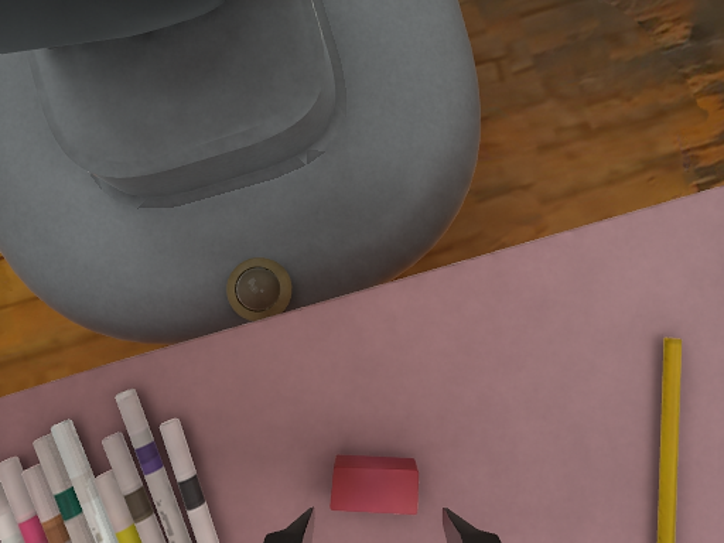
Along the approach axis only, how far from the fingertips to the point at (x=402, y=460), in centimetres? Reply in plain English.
Around 4 centimeters to go.
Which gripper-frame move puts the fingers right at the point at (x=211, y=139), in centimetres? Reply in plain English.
That's 13 centimeters to the left, 21 centimeters up and 20 centimeters forward.
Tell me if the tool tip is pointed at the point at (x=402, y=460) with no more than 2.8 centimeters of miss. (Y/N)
Y
